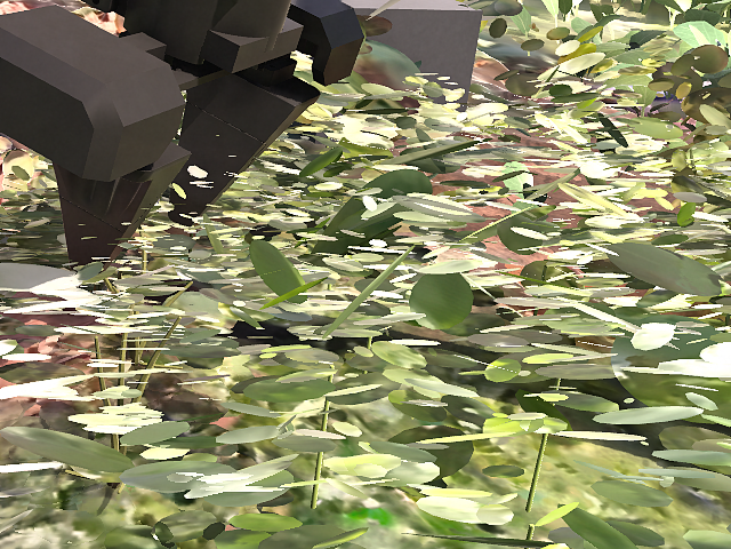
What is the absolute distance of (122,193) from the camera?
363 mm

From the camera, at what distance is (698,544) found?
0.819 feet

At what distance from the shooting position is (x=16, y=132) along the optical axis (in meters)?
0.32

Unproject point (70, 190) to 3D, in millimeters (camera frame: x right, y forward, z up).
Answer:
(-102, 376, 29)

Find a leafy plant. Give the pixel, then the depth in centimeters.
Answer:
[433, 162], 48.5 centimeters

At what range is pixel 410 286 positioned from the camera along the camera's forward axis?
31.7cm

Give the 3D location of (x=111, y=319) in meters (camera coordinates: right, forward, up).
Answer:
(-0.079, 0.338, -0.014)

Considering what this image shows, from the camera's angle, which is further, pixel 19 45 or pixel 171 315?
pixel 171 315

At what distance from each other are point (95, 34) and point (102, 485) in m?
0.16

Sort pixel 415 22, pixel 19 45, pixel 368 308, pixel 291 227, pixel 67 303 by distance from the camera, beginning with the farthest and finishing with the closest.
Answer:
pixel 415 22 > pixel 291 227 > pixel 368 308 > pixel 67 303 > pixel 19 45

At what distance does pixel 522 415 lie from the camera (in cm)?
25.3

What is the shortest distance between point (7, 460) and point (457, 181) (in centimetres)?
21.6

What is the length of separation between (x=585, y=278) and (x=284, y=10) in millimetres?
144

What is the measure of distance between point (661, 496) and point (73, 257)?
0.24 m

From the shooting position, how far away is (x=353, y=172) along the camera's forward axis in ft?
2.03

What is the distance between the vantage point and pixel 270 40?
14.81 inches

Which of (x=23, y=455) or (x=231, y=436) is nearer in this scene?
(x=231, y=436)

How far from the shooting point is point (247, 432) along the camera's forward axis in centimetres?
24.9
